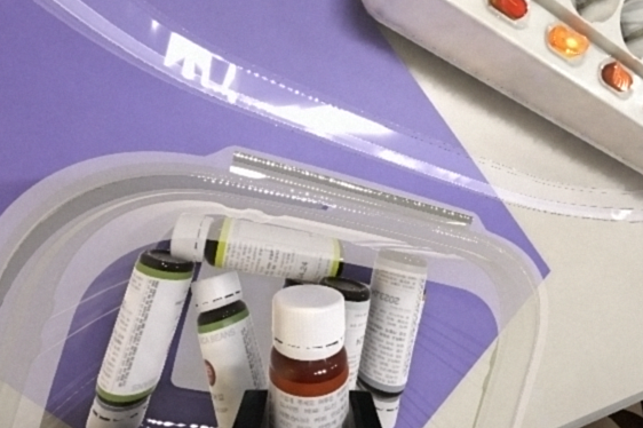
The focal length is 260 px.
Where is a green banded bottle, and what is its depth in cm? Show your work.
Position in the image: (116, 398)
Edge pixels: (111, 338), (166, 356)
Apparent size = √((166 − 111)² + (356 − 338)²) = 58 px
Physical size ≈ 2.4 cm
Depth = focal length × physical size / apparent size = 260 × 2.4 / 58 = 10.8 cm
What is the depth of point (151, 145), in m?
0.125
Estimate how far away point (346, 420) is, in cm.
7.1
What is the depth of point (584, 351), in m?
0.201
